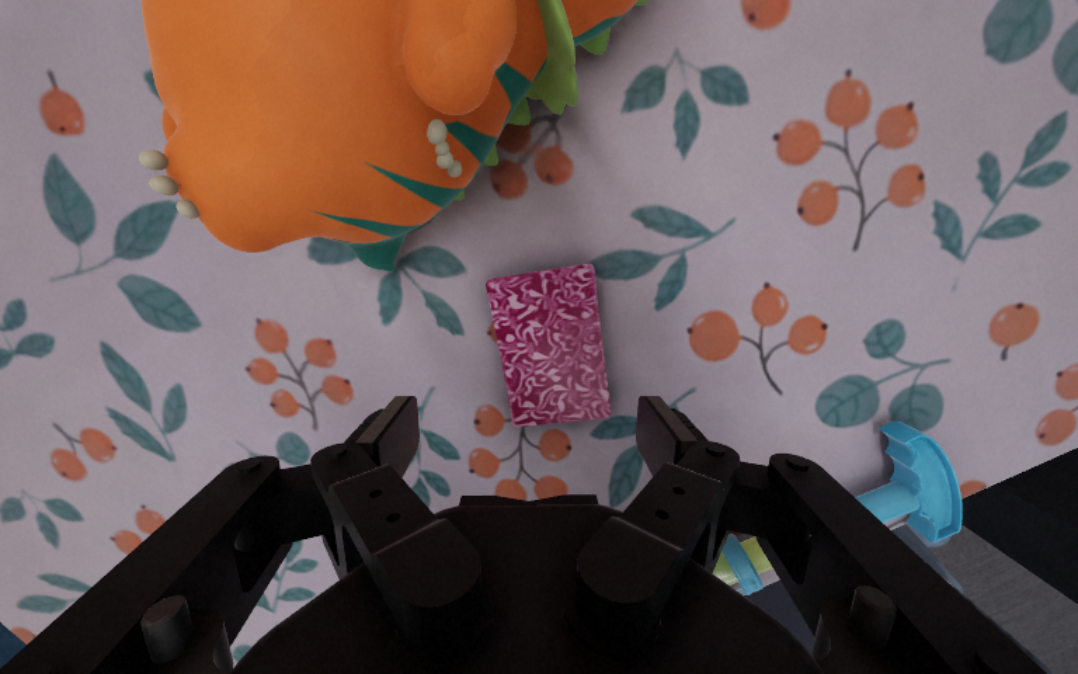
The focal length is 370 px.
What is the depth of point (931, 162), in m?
0.185
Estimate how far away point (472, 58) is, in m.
0.094
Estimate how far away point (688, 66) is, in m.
0.179
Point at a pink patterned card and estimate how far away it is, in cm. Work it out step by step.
Position in the image: (529, 332)
Endpoints: (539, 271), (557, 422)
Span in pixels = √((557 − 539)² + (422 − 271)²) = 152 px
Physical span ≈ 8.6 cm
Distance = focal length × physical span / span in pixels = 370 × 8.6 / 152 = 20.9 cm
